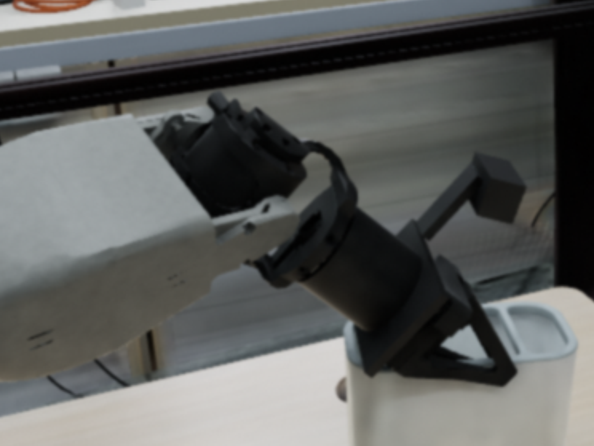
> Between the spot at (245, 230) and the spot at (294, 85), which is at greater depth?
The spot at (294, 85)
> From the camera's point of view, how much farther is the spot at (297, 91) than the spot at (198, 149)? No need to be exact.
48 inches
> So is the spot at (241, 202) further from the camera than 40 inches, would you say?
No
> Am I right that the spot at (548, 373) is closer to the camera than the spot at (540, 154), or not?
Yes
